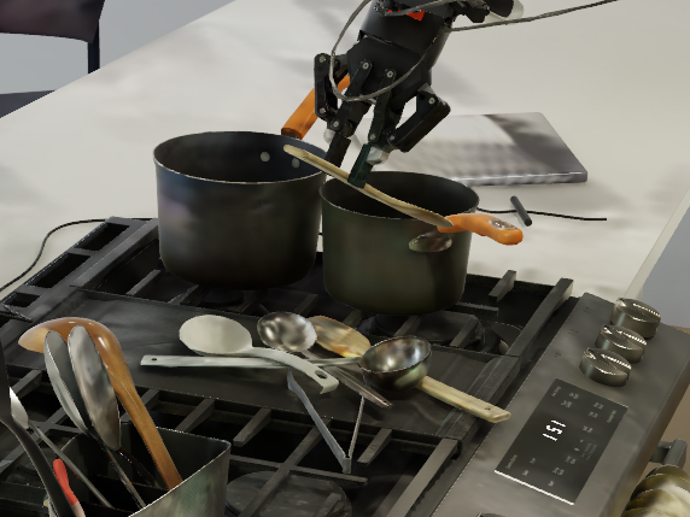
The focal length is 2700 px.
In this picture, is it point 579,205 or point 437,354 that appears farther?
point 579,205

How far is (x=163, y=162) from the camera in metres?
2.928

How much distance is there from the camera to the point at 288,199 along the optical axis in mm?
2836

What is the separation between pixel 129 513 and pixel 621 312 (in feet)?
3.008

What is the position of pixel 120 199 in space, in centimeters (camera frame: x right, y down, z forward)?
(-27.1, -7.1, 325.4)

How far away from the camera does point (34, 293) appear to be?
112.72 inches

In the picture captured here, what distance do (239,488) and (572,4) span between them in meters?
2.003

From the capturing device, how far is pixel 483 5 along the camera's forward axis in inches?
89.74

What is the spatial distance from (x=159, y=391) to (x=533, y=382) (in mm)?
385

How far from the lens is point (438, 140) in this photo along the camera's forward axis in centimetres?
349.3

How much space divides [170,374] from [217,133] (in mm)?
420

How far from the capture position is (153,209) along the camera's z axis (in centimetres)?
322.4

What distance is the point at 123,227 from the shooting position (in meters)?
3.095

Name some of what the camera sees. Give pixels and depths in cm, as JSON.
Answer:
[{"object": "metal utensil", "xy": [414, 358], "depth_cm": 264.2}, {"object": "wooden cooking spoon", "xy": [313, 158], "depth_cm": 231.1}]

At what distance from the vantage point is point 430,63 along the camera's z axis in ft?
7.781

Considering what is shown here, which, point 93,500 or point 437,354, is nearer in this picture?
point 93,500

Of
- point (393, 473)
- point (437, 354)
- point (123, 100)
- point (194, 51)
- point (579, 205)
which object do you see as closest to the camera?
point (393, 473)

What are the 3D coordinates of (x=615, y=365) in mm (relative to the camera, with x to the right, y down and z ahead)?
(279, 111, 2784)
